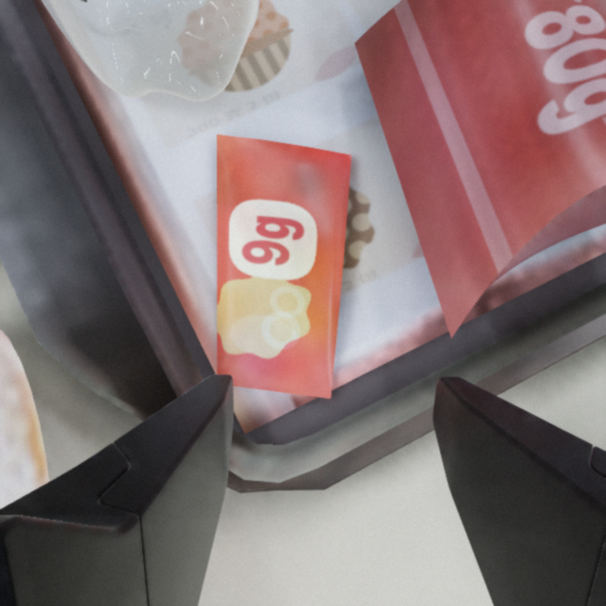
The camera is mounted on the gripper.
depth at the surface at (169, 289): 7 inches
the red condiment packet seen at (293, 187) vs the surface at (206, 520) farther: the red condiment packet seen at (293, 187)
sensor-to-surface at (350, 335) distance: 7 inches
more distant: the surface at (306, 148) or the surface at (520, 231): the surface at (306, 148)
